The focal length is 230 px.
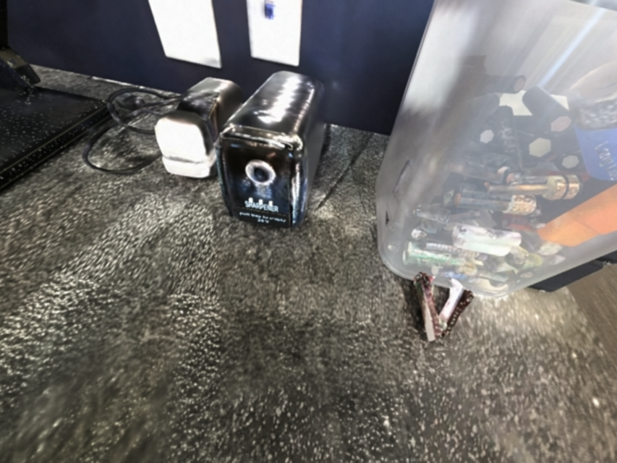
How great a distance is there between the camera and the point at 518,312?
21.0 cm

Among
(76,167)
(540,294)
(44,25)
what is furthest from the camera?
(44,25)

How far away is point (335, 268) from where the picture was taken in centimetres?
22.4

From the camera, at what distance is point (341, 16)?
29.7 cm

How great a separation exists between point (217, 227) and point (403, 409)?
224 millimetres

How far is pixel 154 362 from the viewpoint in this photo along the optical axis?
167mm

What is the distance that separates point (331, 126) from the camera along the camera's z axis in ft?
1.305

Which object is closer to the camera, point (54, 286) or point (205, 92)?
point (54, 286)

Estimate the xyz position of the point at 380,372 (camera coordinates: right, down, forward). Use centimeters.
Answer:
(5.7, 10.8, 17.1)

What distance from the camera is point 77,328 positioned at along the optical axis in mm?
178

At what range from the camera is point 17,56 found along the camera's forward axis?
0.309 meters

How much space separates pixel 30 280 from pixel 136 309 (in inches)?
3.42

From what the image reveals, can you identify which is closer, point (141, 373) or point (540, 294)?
point (141, 373)

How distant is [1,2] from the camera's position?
0.264 meters

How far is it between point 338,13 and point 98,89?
1.270 feet

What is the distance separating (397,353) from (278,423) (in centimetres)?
10.0

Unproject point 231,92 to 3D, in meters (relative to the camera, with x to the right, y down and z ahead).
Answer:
(-0.095, -0.180, 0.303)
